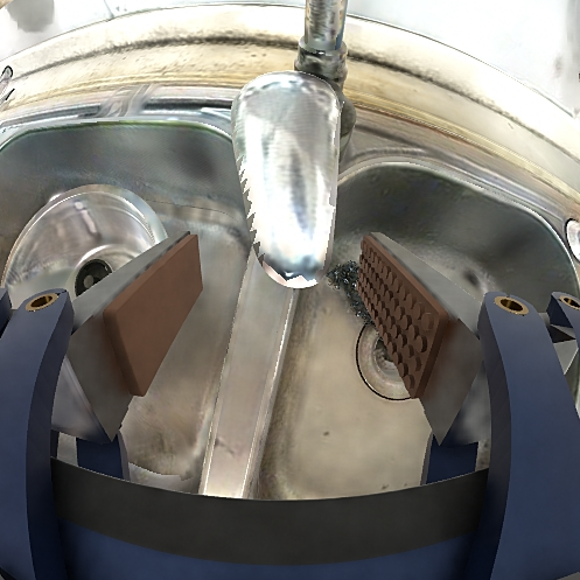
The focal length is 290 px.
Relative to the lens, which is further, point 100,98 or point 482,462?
point 482,462

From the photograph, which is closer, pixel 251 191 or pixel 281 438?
pixel 251 191

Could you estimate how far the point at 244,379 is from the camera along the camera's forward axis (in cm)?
16.0

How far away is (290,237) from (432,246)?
0.273 metres

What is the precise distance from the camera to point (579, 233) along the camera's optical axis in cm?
17.4

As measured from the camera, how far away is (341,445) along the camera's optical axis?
0.288 metres

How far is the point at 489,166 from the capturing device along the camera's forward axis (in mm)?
191

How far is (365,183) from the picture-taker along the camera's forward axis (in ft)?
0.710

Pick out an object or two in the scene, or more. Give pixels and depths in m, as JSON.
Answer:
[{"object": "sink tap", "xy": [336, 70], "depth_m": 0.120}]

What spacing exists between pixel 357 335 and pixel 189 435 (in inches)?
8.69

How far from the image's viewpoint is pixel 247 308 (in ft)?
0.551

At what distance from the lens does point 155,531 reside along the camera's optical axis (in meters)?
0.014

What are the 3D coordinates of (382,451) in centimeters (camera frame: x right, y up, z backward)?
(10.6, -18.5, -28.7)

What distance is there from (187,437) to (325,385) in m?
0.165

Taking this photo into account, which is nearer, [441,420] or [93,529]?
[93,529]

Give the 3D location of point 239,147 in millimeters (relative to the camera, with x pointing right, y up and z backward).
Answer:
(-20, 56, -103)

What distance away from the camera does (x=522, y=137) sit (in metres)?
0.206

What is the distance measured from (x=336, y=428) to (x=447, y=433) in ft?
0.930
